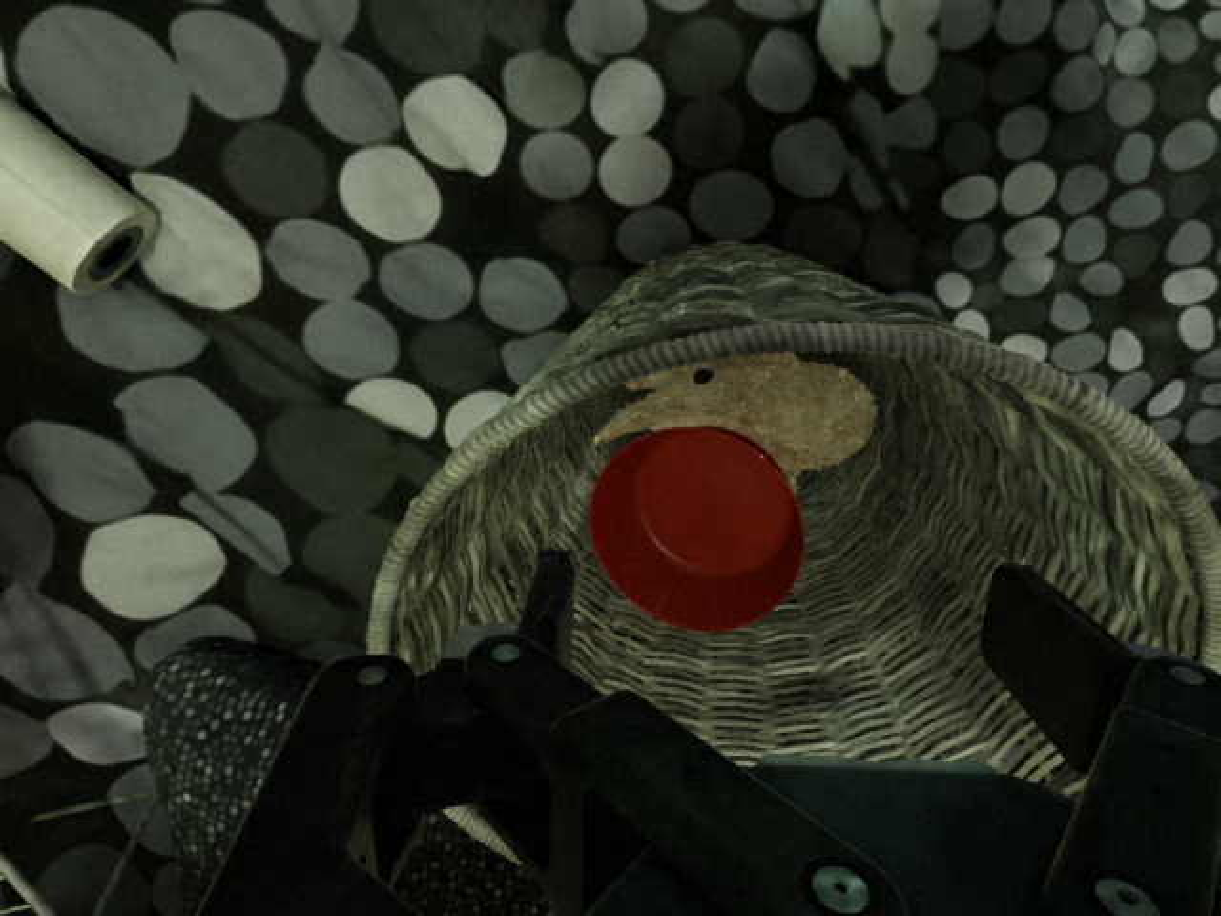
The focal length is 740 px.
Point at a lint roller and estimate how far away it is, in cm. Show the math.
Location: (77, 239)
Endpoints: (11, 246), (83, 156)
Size in pixels = sqrt((83 - 11)^2 + (246 - 156)^2) = 115 px
True size ≈ 5.9 cm
Depth = focal length * true size / size in pixels = 740 * 5.9 / 115 = 38.0 cm
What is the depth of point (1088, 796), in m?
0.078
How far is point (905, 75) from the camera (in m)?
0.387
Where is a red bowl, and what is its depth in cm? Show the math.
Location: (695, 562)
Endpoints: (589, 528), (804, 528)
Size in pixels = 804 - 589 = 215 px
True size ≈ 11.9 cm
Depth = focal length * true size / size in pixels = 740 * 11.9 / 215 = 41.0 cm
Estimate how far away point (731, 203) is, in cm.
43.6
